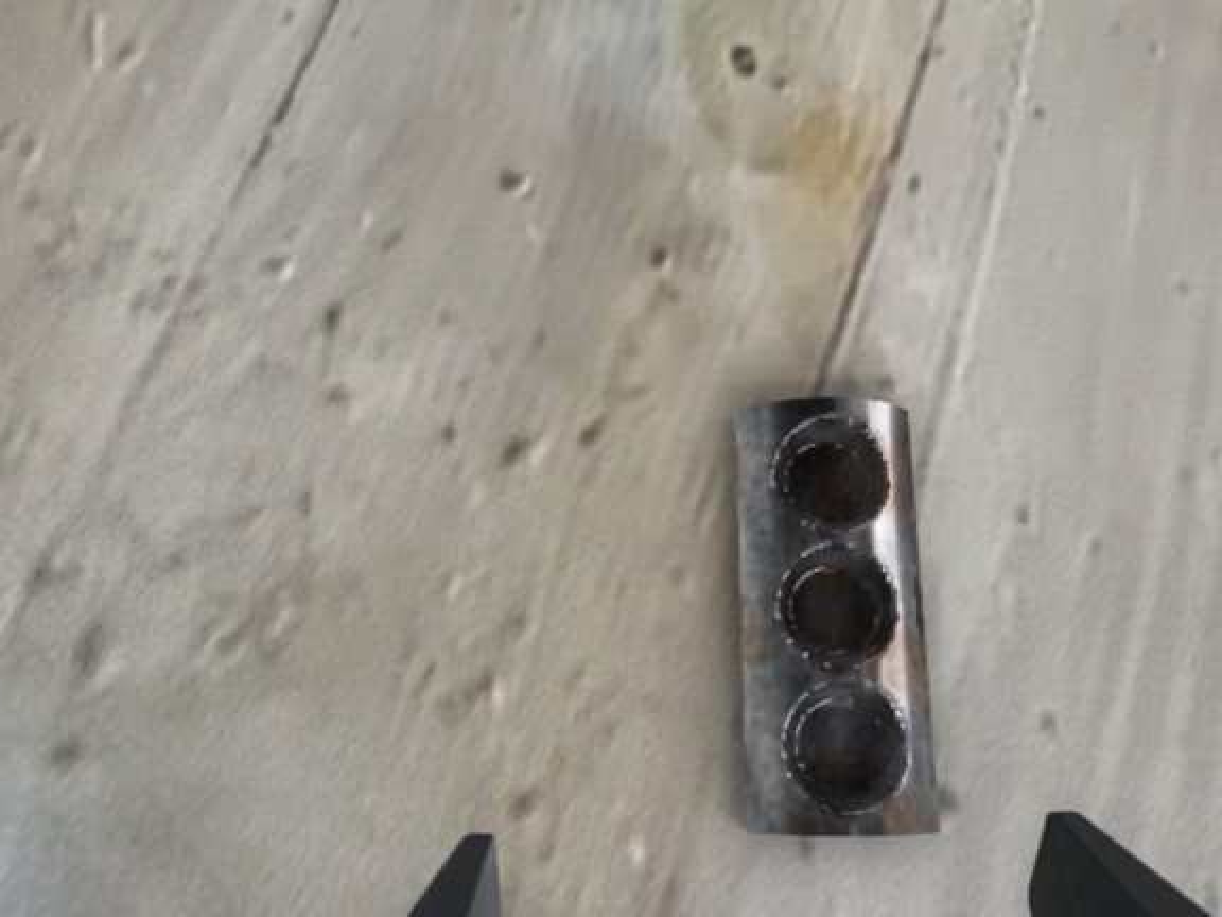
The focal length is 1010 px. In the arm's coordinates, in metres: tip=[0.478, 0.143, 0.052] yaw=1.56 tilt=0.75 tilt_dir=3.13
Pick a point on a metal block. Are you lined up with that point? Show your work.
Metal block: at (815, 497)
Spot straight below the gripper: (724, 816)
Error right in the picture ≈ 0.017 m
Error up in the picture ≈ 0.055 m
Picture right, in the arm's axes = (cos(yaw), sin(yaw)) = (cos(1.56), sin(1.56)) = (0.011, 1.000)
Picture up, in the arm's axes = (-sin(yaw), cos(yaw)) = (-1.000, 0.011)
Move = error right * picture right + error up * picture up = 0.017 * (0.011, 1.000) + 0.055 * (-1.000, 0.011) = (-0.055, 0.018) m
Target = tip + move = (0.478, 0.143) + (-0.055, 0.018) = (0.423, 0.161) m
Length of the move = sqrt((-0.055)^2 + 0.018^2) = 0.058 m
Lined up (within 0.02 m)? 0.058 >= 0.02, so no
